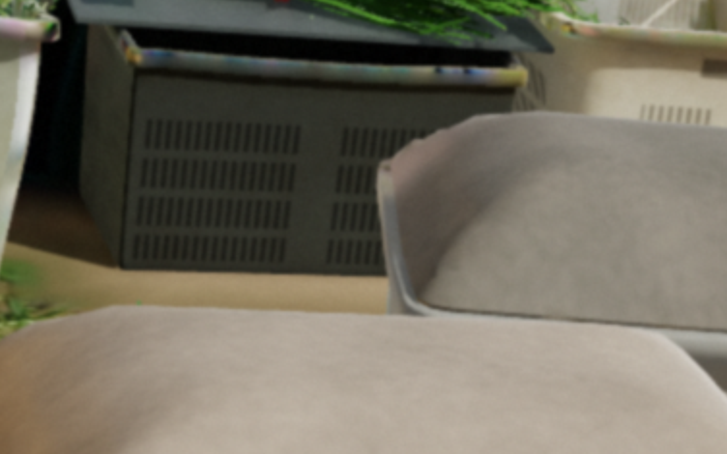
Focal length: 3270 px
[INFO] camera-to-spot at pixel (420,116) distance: 409 centimetres
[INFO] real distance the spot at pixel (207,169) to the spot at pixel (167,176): 5 centimetres
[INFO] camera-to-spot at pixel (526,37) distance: 418 centimetres
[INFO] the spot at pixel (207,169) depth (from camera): 405 centimetres
